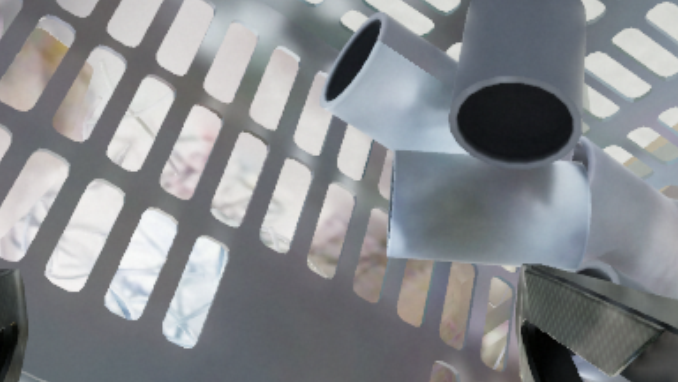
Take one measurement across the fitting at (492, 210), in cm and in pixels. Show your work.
Actual size ≈ 6.6 cm
Edges: (388, 203), (589, 217)
Size in the image = √((589 − 388)² + (217 − 203)²) = 201 px
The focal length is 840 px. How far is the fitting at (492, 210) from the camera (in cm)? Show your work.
Depth = focal length × actual size / size in the image = 840 × 6.6 / 201 = 27.6 cm
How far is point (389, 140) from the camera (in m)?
0.31
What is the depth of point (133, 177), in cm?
26.8
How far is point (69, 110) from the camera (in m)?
1.11
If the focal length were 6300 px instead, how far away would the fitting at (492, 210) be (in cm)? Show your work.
Depth = focal length × actual size / size in the image = 6300 × 6.6 / 201 = 206.9 cm
